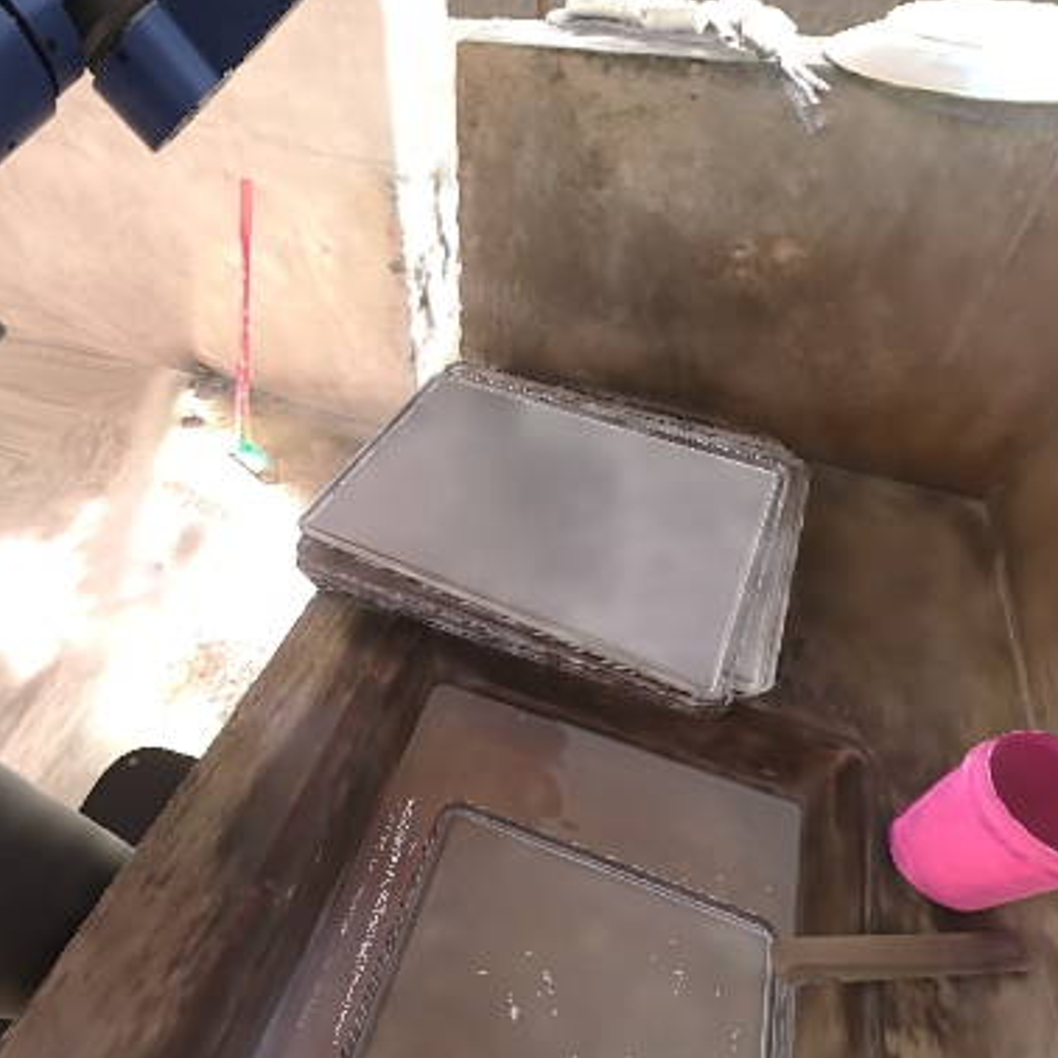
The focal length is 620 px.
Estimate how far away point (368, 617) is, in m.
0.665
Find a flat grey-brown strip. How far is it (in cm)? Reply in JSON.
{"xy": [978, 955], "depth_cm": 45.4}
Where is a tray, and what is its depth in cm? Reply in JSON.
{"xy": [754, 681], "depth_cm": 54.5}
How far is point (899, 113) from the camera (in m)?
0.527
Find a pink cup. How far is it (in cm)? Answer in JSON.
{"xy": [992, 852], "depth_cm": 40.5}
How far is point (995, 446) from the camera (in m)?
0.701
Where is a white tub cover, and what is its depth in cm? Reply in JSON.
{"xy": [916, 57], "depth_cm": 48.3}
